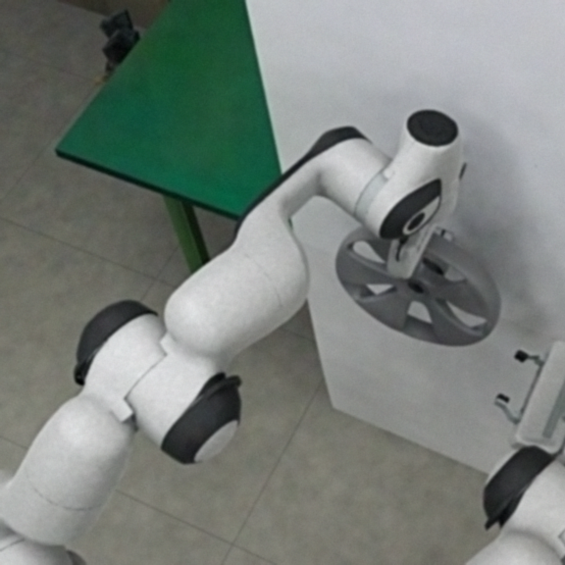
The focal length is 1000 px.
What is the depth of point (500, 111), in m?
1.43
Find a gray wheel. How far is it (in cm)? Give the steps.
Location: (479, 290)
Opposite edges: (340, 244), (497, 322)
Span in the image = √((497 − 340)² + (322 − 244)²) = 175 px
Actual span ≈ 28.7 cm
Depth = focal length × actual span / span in the image = 1000 × 28.7 / 175 = 164.0 cm
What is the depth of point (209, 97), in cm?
218.5
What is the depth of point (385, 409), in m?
2.52
